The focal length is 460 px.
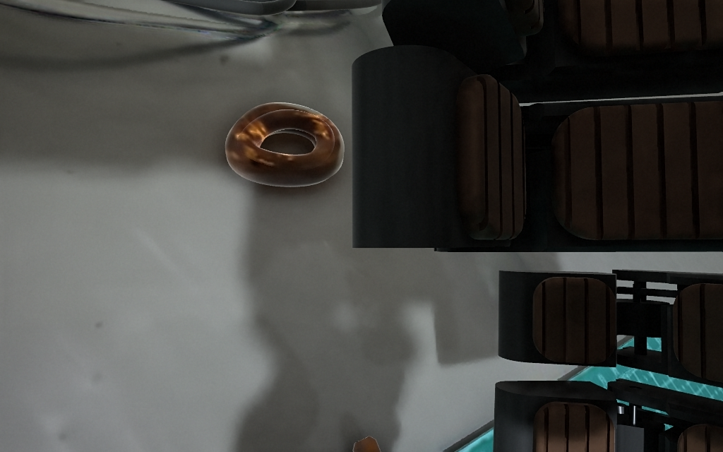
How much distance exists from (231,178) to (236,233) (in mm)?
22

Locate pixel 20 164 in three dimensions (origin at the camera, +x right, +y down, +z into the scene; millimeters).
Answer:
(-93, -17, 125)

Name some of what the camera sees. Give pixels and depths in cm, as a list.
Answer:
- copper ring (299, 169): 15.3 cm

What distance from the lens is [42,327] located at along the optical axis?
0.106m

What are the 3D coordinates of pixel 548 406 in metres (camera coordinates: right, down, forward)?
(0.037, 0.036, 0.092)

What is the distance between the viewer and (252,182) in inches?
6.14

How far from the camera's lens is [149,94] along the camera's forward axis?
157 mm

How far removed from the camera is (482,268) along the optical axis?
183 mm

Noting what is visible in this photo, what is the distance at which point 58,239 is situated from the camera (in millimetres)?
118

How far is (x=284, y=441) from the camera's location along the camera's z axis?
0.380 feet

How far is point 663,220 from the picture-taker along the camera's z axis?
0.059 meters

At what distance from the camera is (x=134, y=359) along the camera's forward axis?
0.111 meters

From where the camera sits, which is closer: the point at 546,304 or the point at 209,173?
the point at 546,304

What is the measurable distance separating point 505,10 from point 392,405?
0.115 m

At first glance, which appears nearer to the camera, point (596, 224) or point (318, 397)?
point (596, 224)

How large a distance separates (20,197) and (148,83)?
0.060 m

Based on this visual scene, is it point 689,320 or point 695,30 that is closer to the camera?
point 695,30

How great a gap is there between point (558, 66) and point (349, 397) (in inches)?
4.03
